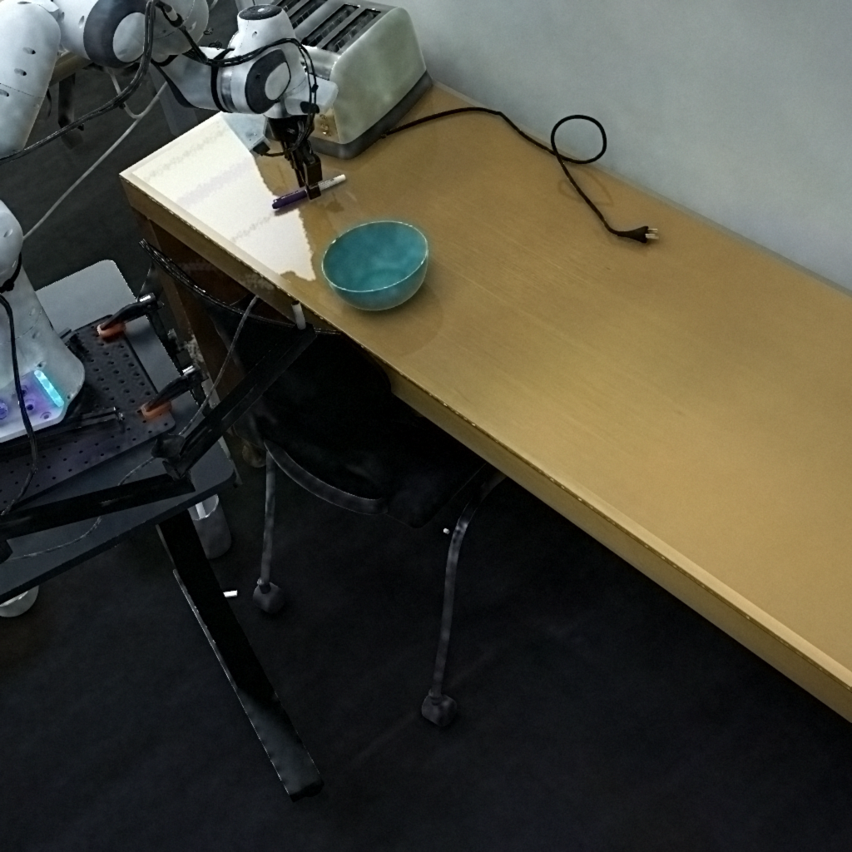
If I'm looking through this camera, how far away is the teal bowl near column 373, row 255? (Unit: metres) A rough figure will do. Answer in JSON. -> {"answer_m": 2.5}
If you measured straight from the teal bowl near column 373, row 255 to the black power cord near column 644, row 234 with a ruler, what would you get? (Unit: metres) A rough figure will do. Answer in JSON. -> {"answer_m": 0.4}
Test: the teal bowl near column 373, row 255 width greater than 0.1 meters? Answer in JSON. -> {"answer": true}
